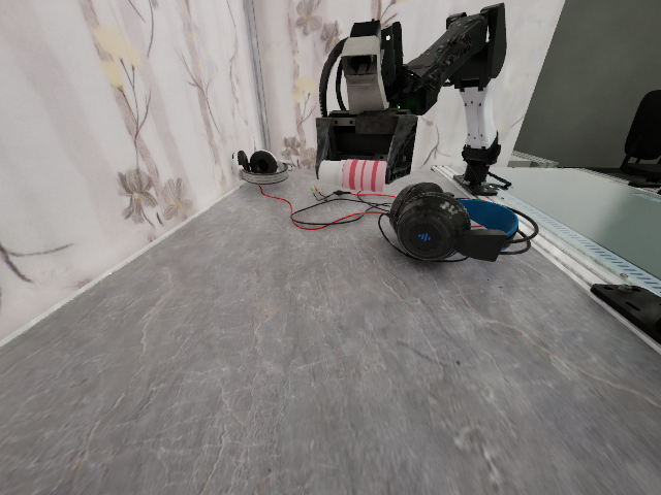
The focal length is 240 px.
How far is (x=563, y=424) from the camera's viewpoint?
0.201 m

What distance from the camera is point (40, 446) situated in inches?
7.46

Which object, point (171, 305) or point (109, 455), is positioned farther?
point (171, 305)

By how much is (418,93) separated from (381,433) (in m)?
0.420

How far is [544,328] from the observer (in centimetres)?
28.9

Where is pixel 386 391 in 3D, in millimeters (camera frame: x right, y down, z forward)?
(52, 133, 225)

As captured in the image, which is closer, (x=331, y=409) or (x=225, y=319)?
(x=331, y=409)

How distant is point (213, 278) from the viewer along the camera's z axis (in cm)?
37.4

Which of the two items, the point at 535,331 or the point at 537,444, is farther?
the point at 535,331

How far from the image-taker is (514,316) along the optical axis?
306 millimetres

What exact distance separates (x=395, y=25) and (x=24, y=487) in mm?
557

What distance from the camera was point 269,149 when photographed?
1.074 m

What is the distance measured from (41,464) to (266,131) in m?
1.082

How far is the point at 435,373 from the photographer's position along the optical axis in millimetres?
240

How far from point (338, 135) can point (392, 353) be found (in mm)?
270

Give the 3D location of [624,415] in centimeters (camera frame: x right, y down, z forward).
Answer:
(25.0, 14.3, 20.7)

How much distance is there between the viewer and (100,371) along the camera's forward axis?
0.243 meters
